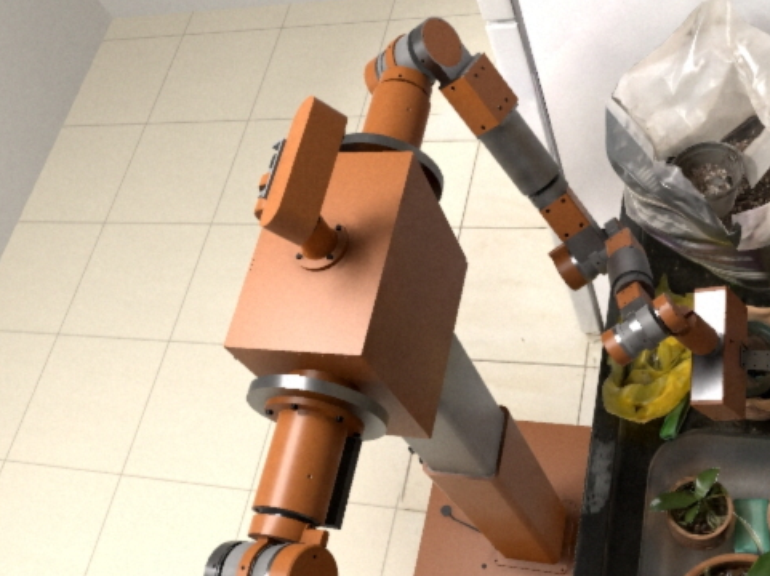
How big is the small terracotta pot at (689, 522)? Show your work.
Physical size ≈ 11.6 cm
Opposite edges: (680, 480), (710, 550)
Size in the image = sqrt((710 - 680)^2 + (550 - 480)^2) = 76 px
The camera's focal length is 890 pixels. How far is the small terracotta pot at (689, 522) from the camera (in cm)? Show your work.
Depth = focal length * physical size / size in the image = 890 * 11.6 / 76 = 135.8 cm
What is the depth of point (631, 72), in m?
1.368
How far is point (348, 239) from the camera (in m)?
1.020
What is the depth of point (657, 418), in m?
1.424
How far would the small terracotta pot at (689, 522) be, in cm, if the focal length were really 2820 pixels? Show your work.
Depth = focal length * physical size / size in the image = 2820 * 11.6 / 76 = 430.4 cm
